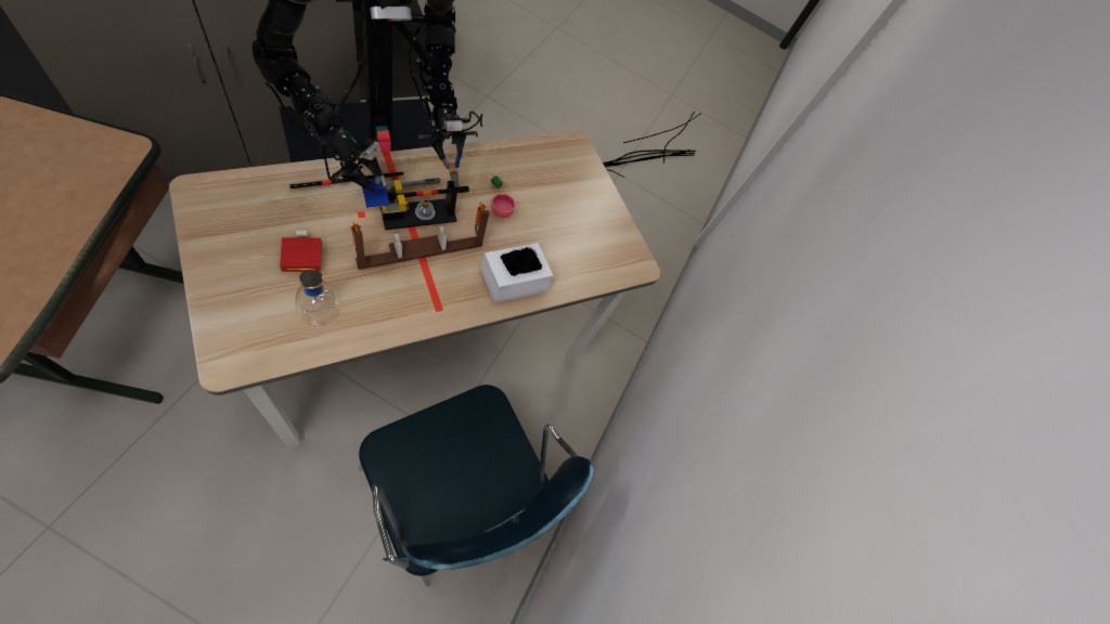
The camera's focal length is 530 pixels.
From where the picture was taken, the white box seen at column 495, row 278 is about 1.34m away.
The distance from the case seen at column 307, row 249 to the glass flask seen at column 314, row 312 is 0.21m.
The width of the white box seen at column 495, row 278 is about 0.17m.
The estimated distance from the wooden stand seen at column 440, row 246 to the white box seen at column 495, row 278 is 0.20m.
